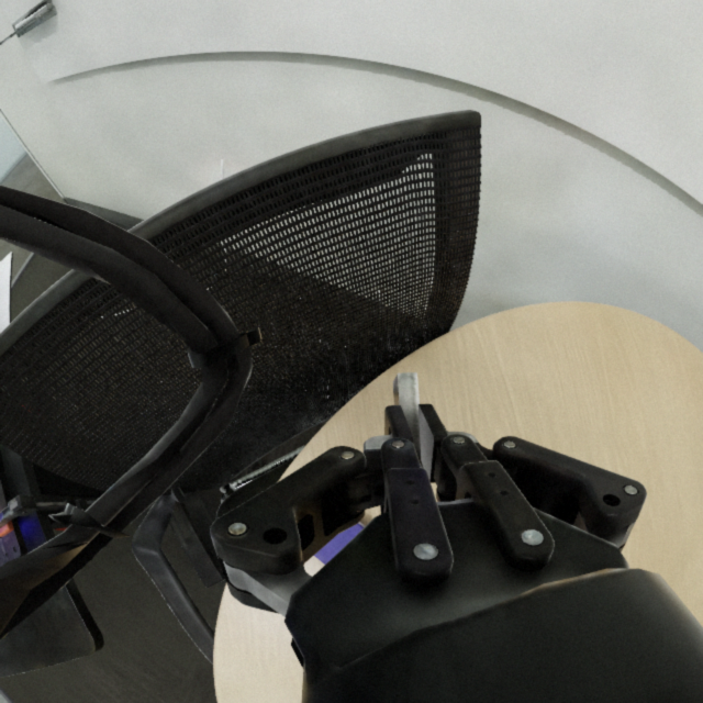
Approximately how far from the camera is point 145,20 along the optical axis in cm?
39.2

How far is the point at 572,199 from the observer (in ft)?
1.59

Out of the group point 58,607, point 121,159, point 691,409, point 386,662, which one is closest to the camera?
point 386,662

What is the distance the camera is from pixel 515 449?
0.11m

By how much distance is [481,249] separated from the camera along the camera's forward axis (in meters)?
0.71

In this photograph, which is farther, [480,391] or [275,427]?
[275,427]

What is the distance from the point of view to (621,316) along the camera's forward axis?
1.295 feet

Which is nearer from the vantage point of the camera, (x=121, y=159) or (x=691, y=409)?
(x=691, y=409)

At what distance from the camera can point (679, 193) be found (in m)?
0.35

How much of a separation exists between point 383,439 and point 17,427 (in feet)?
0.95

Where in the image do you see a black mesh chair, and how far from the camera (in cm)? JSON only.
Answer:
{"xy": [450, 156], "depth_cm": 23.1}

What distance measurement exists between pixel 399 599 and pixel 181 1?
0.78 metres

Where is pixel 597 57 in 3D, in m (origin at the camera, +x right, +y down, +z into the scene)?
(0.297, -0.355, 0.250)

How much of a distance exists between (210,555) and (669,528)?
1.05m

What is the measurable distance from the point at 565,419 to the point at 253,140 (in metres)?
0.80

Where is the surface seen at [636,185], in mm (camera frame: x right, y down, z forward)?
(447, -261, 389)

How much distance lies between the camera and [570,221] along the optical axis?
527 mm

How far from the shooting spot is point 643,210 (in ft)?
1.37
